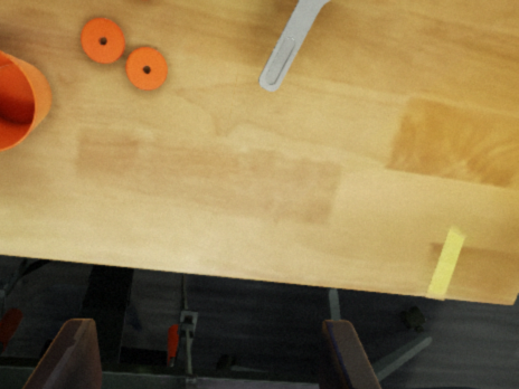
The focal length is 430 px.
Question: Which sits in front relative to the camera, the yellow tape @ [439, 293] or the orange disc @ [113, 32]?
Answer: the orange disc

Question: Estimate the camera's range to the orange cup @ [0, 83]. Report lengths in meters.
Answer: about 0.378 m

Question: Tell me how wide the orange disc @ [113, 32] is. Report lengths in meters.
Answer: about 0.038 m

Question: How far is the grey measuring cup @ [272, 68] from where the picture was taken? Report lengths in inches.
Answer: about 14.1 in

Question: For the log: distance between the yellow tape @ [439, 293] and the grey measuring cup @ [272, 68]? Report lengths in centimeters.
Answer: about 35.4 cm

